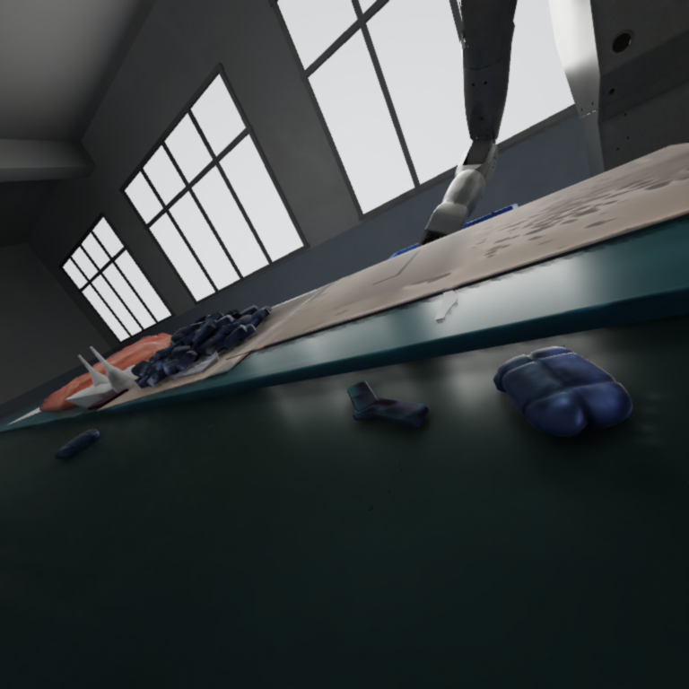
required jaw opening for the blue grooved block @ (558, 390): 4.2 cm
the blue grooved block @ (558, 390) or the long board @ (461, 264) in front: the blue grooved block
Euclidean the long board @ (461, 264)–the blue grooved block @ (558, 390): 24.3 cm
